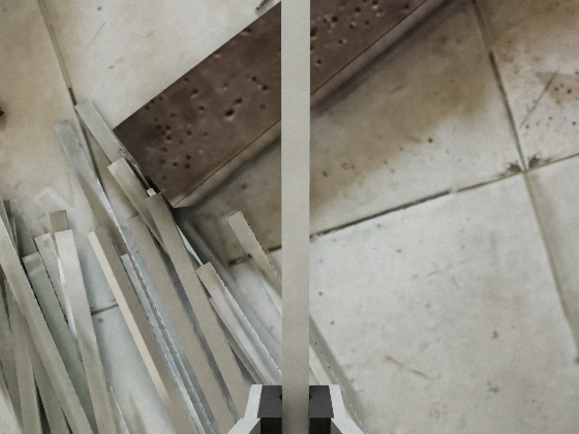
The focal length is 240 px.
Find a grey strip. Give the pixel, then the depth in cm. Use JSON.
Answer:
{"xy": [253, 252], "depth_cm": 17.6}

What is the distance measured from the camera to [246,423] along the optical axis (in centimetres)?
9.6

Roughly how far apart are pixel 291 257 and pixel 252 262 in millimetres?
84

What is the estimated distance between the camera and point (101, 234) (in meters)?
0.170

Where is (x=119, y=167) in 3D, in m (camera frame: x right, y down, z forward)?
(-0.118, -0.035, 0.165)

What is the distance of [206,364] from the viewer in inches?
7.11

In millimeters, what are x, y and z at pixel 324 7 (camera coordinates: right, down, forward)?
(22, -129, 132)

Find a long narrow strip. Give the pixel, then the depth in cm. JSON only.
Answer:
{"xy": [48, 310], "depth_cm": 17.8}

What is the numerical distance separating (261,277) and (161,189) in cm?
9.0

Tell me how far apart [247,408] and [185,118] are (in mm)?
150

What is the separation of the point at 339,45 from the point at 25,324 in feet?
0.928

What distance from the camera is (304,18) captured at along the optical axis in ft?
0.282

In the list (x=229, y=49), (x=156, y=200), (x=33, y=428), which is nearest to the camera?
(x=229, y=49)

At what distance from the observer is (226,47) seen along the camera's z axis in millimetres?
136

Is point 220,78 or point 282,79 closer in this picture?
point 282,79

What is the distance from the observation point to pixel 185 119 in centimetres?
14.1

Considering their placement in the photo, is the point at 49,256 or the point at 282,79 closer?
the point at 282,79

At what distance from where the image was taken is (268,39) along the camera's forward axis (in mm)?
135

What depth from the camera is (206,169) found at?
14.4cm
